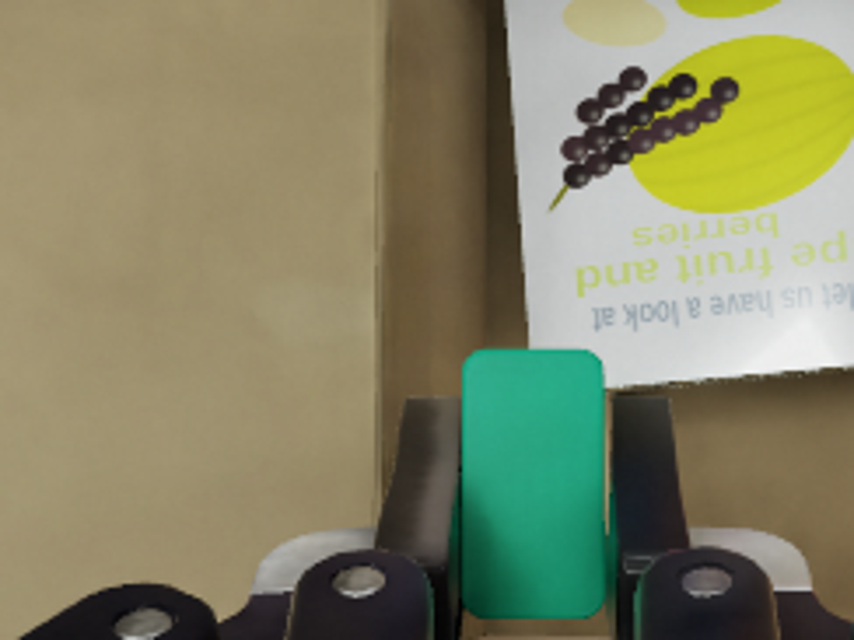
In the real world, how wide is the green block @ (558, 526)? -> 0.6 in
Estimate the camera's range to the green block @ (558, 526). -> 6.1 in
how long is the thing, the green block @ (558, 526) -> 1.1 in
